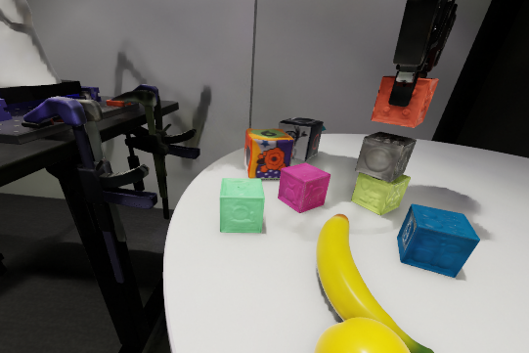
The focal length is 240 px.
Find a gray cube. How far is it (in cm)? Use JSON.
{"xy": [393, 157], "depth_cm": 33.1}
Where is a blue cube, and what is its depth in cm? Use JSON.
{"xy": [428, 235], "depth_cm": 25.5}
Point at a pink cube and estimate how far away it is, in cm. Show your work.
Position in the image: (305, 190)
Endpoints: (278, 185), (327, 191)
Apparent size = √((327 - 278)² + (191 - 185)²) = 49 px
True size ≈ 7.5 cm
Depth = focal length · true size / apparent size = 240 · 7.5 / 49 = 36.7 cm
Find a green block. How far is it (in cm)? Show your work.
Position in the image: (239, 207)
Endpoints: (242, 177), (242, 232)
Apparent size = 232 - 177 = 55 px
True size ≈ 7.4 cm
Depth = focal length · true size / apparent size = 240 · 7.4 / 55 = 32.3 cm
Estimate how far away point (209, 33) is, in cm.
117.2
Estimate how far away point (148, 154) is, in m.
1.522
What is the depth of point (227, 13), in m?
1.125
